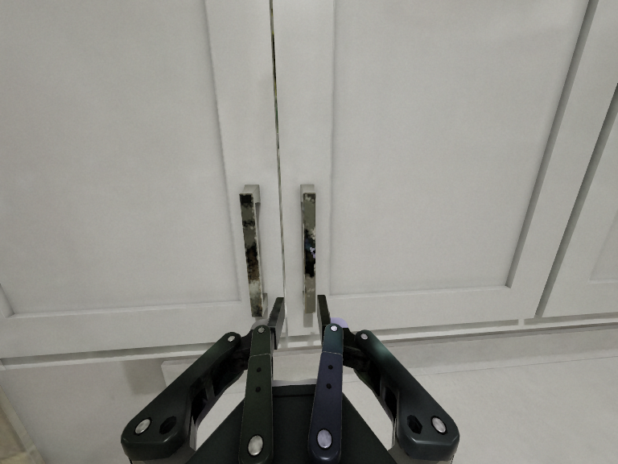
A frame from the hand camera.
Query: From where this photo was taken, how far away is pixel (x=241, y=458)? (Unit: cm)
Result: 6.3 cm
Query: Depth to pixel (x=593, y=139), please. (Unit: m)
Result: 0.219 m
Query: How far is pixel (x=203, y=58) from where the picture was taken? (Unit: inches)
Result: 6.9 in
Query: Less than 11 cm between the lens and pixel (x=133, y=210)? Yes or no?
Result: no
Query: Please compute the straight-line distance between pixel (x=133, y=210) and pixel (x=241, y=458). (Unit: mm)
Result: 243 mm
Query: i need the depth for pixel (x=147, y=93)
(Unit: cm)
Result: 17.7 cm
